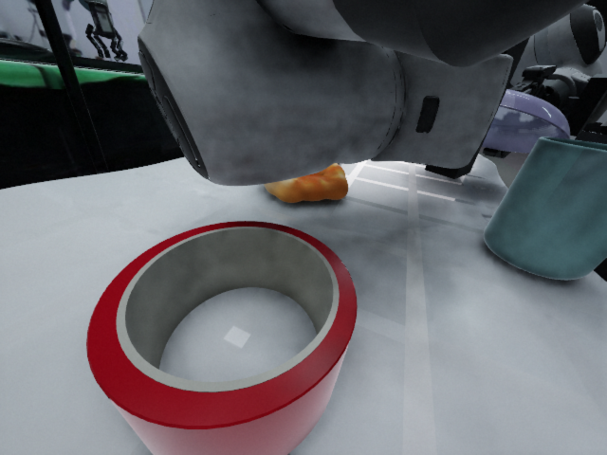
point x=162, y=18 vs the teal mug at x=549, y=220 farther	the teal mug at x=549, y=220
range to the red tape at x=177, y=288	114 millimetres
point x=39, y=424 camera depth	83 millimetres
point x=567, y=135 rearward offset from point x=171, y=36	177 millimetres
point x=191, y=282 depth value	121 millimetres
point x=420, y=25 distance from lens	55 millimetres
